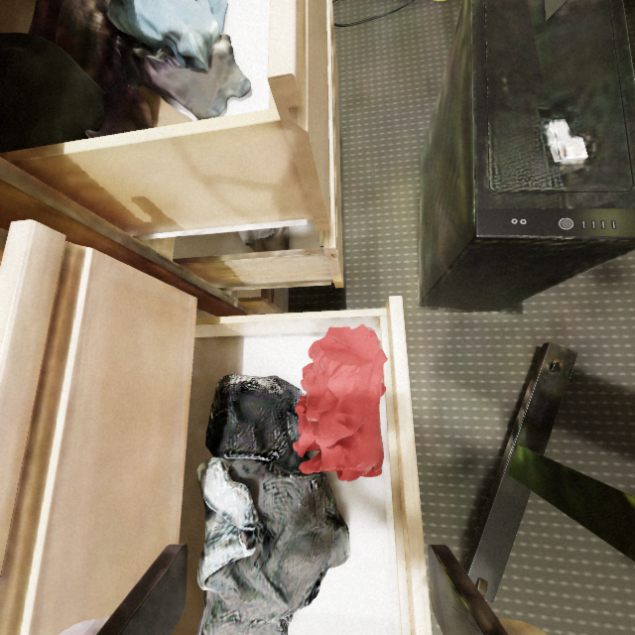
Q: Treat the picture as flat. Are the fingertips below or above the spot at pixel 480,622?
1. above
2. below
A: 1
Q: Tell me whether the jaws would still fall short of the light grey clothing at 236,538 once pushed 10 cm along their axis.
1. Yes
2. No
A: 1
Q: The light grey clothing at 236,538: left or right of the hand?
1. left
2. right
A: 1
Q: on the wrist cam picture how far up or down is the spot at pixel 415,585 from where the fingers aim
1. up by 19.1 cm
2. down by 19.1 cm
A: 2
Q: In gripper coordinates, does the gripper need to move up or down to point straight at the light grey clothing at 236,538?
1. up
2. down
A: 2
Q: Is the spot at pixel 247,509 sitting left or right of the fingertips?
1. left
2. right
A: 1
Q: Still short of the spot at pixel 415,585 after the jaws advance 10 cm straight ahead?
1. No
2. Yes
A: 2
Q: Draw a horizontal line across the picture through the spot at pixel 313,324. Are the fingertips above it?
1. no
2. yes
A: 1
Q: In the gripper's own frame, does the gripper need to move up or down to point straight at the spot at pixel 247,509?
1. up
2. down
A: 2
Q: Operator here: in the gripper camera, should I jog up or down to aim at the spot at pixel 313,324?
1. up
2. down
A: 1
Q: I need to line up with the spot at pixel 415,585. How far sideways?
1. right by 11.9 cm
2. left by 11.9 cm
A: 1
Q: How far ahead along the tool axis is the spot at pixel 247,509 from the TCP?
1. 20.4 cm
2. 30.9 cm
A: 2
